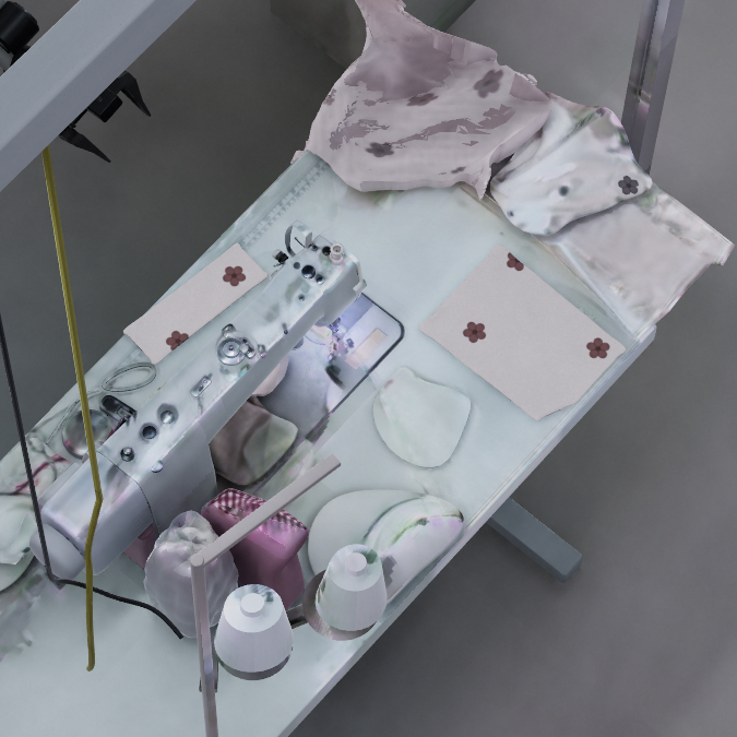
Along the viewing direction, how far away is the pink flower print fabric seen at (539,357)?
approximately 14.7 ft
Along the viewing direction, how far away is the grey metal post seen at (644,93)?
approximately 15.8 ft
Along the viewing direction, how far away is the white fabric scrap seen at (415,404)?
approximately 14.6 ft
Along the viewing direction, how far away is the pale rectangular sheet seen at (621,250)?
approximately 14.9 ft
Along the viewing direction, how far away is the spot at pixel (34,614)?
approximately 14.2 ft
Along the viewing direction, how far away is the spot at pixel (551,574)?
approximately 17.0 ft
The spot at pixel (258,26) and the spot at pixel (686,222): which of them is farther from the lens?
the spot at pixel (258,26)
